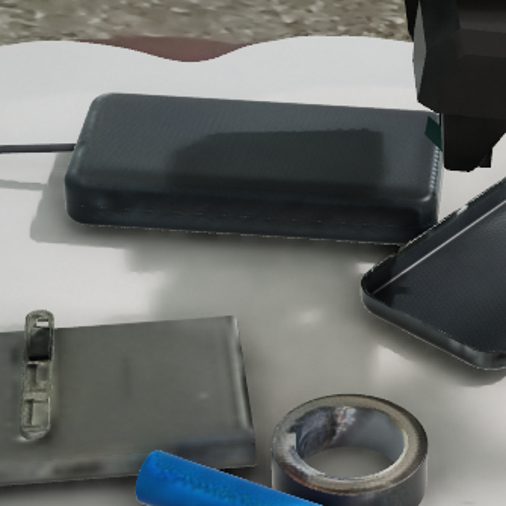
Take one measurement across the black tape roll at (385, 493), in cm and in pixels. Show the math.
Actual size ≈ 4.9 cm
Edge pixels: (272, 463), (427, 463)
Size in pixels = 427 − 272 = 155 px
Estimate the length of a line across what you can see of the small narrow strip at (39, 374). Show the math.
Actual size ≈ 1.1 cm
Edge pixels: (22, 374), (52, 375)
Size in pixels = √((52 − 22)² + (375 − 374)²) = 30 px
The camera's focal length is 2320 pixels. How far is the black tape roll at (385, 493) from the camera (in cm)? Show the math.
Distance from the camera = focal length × actual size / size in pixels = 2320 × 4.9 / 155 = 73.3 cm
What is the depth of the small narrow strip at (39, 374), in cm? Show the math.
Distance from the camera = focal length × actual size / size in pixels = 2320 × 1.1 / 30 = 85.1 cm
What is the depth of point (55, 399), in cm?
77.4
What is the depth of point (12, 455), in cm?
75.2
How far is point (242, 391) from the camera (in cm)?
77.7
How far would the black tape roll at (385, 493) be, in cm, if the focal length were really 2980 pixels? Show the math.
Distance from the camera = focal length × actual size / size in pixels = 2980 × 4.9 / 155 = 94.2 cm
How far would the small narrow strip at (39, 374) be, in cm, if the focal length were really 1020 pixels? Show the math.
Distance from the camera = focal length × actual size / size in pixels = 1020 × 1.1 / 30 = 37.4 cm
